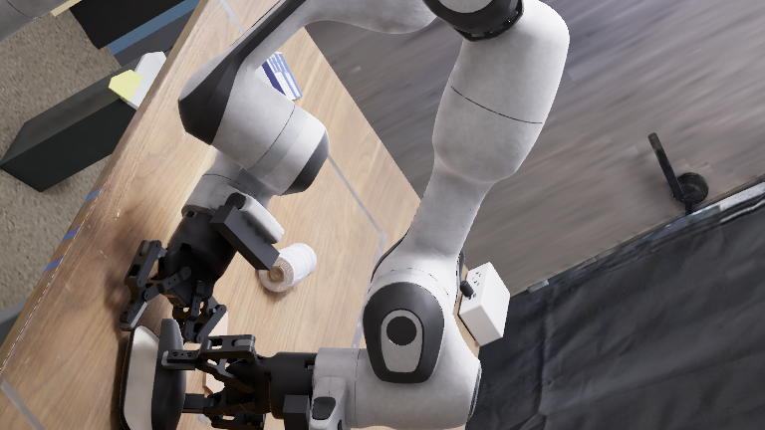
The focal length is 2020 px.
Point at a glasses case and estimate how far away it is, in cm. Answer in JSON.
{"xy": [160, 394], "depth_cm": 218.9}
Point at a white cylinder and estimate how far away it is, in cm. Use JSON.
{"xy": [290, 264], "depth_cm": 264.3}
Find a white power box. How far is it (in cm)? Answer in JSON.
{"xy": [473, 310], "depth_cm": 321.5}
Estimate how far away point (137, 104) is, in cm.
386.2
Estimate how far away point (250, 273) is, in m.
2.65
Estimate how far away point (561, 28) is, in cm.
206.5
